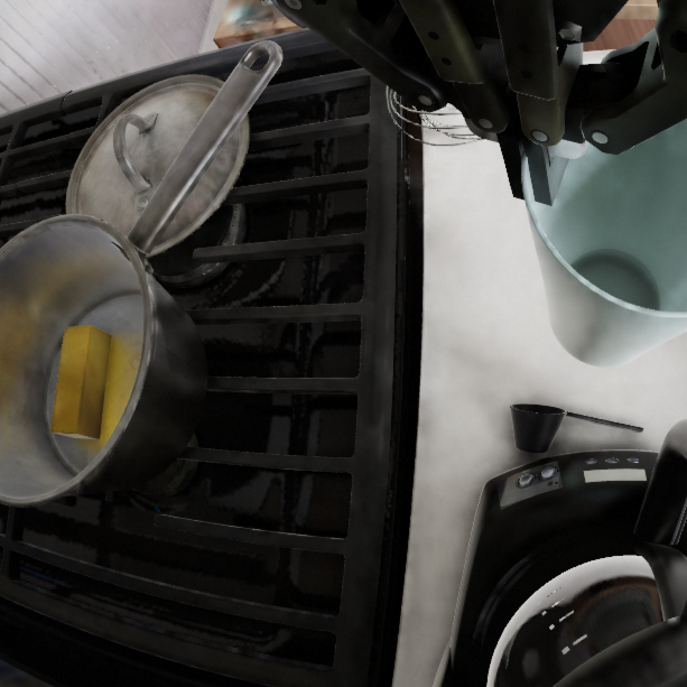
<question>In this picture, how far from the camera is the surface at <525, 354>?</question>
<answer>14.5 inches.</answer>
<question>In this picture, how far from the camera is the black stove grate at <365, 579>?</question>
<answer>12.8 inches.</answer>
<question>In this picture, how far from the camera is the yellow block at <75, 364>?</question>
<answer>15.4 inches.</answer>
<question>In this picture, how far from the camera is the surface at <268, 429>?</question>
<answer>17.3 inches.</answer>
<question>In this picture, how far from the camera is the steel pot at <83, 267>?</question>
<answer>15.5 inches.</answer>
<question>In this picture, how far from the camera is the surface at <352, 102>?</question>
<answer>18.4 inches.</answer>
